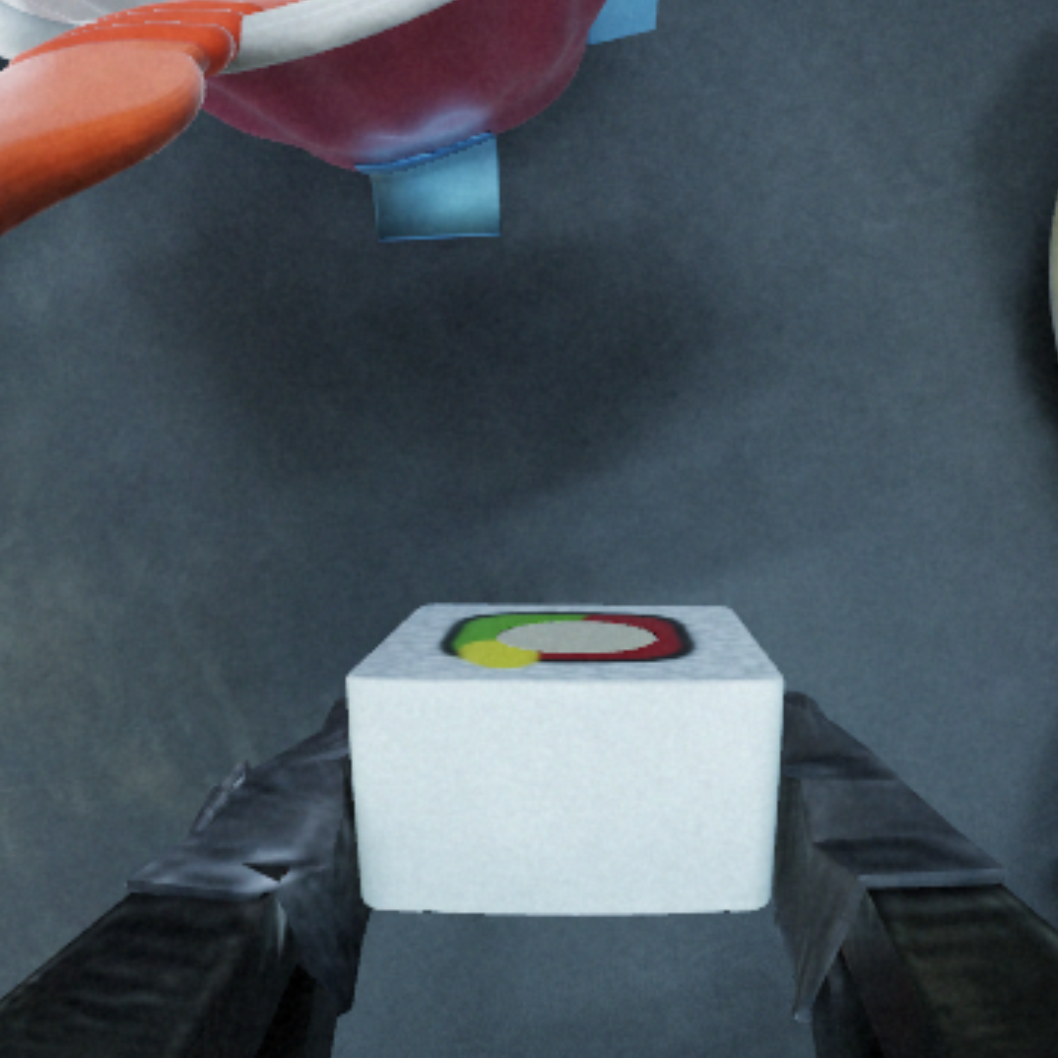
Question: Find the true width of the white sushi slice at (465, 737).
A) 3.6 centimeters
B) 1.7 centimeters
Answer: A)

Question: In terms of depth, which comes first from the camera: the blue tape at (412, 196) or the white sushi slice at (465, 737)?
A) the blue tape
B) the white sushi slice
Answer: B)

